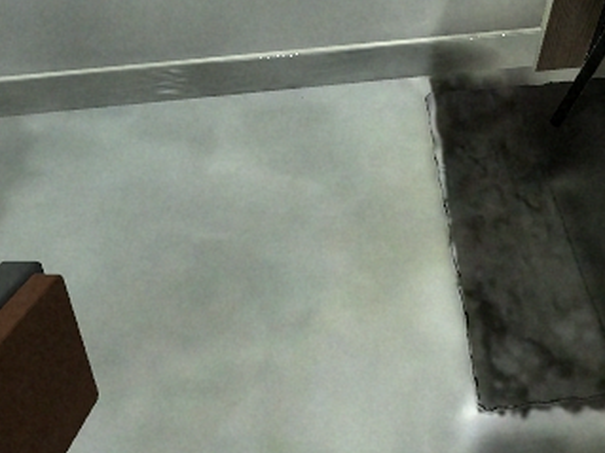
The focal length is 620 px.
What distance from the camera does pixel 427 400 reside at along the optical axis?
2.245ft

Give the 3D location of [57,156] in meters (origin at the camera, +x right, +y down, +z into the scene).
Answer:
(-0.333, -0.101, 0.935)

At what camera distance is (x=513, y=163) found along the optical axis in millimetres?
811

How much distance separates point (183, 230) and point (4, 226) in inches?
9.20

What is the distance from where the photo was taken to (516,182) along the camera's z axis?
79.5cm

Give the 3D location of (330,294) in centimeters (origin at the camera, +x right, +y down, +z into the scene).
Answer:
(4.0, 8.2, 76.6)

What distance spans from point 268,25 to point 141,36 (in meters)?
0.169

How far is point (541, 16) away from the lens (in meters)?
0.831

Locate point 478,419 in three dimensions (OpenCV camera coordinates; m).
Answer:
(0.196, 0.211, 0.665)

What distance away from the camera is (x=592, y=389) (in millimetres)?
651

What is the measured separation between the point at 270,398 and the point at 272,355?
50 mm

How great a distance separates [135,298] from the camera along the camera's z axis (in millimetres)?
803

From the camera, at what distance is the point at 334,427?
687mm

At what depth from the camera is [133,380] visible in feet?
2.465

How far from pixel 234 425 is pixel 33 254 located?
1.160 feet

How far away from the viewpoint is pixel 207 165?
891 millimetres
